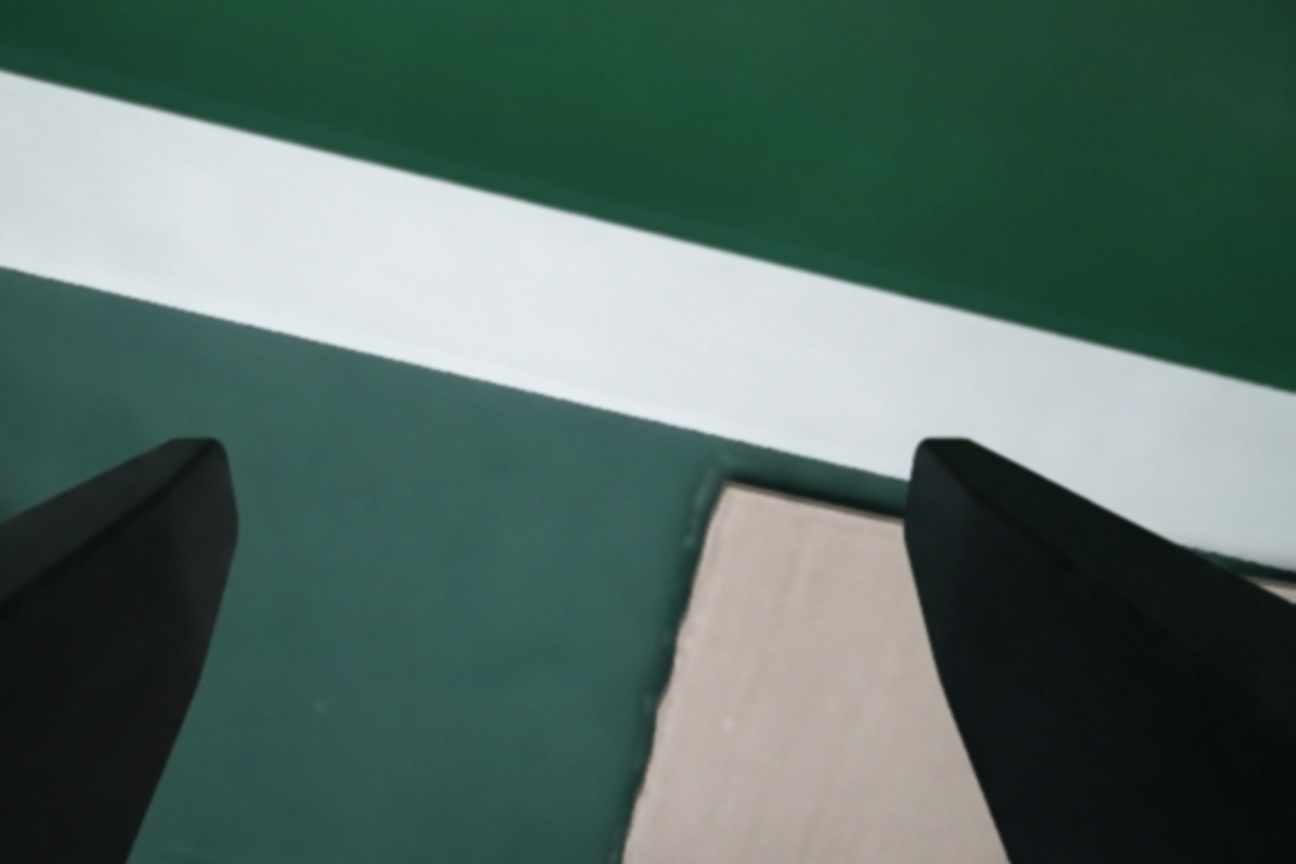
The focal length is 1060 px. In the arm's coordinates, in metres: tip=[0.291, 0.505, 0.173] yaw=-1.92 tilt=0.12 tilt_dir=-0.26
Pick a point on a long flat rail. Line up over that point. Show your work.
Long flat rail: at (519, 266)
Spot straight below the gripper: (584, 222)
Offset right in the picture ≈ -0.014 m
Offset up in the picture ≈ -0.009 m
Picture right, in the arm's axes = (cos(yaw), sin(yaw)) = (cos(-1.92), sin(-1.92)) = (-0.342, -0.940)
Picture up, in the arm's axes = (-sin(yaw), cos(yaw)) = (0.940, -0.342)
Move = offset right * picture right + offset up * picture up = -0.014 * (-0.342, -0.940) + (-0.009) * (0.940, -0.342) = (-0.004, 0.016) m
Goal = tip + move = (0.291, 0.505) + (-0.004, 0.016) = (0.287, 0.521) m
Length of the move = sqrt((-0.004)^2 + 0.016^2) = 0.016 m
Lined up before the move (within 0.02 m)? 0.016 < 0.02, so yes
